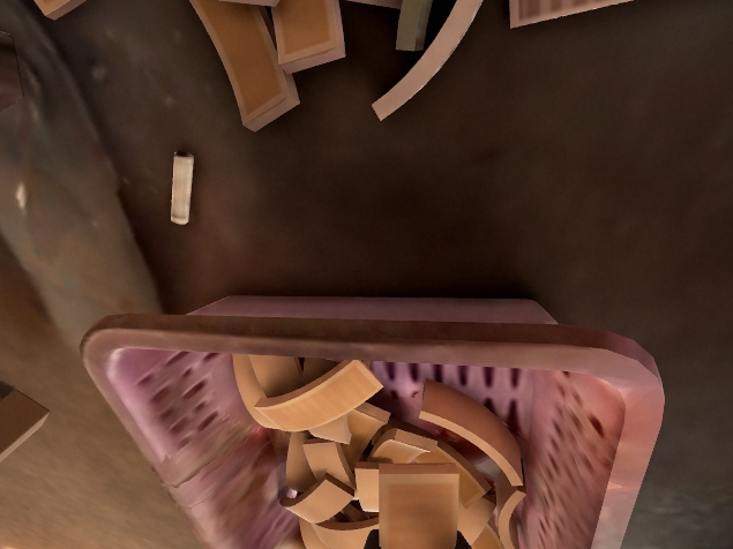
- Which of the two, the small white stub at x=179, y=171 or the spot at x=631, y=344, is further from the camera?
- the small white stub at x=179, y=171
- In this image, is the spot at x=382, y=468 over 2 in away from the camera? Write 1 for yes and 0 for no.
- 1
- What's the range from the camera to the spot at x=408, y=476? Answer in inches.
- approximately 4.0 in
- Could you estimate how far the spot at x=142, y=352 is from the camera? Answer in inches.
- approximately 6.8 in
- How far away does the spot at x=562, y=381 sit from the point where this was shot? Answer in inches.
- approximately 5.8 in
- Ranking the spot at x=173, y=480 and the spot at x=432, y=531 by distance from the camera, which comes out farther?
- the spot at x=173, y=480
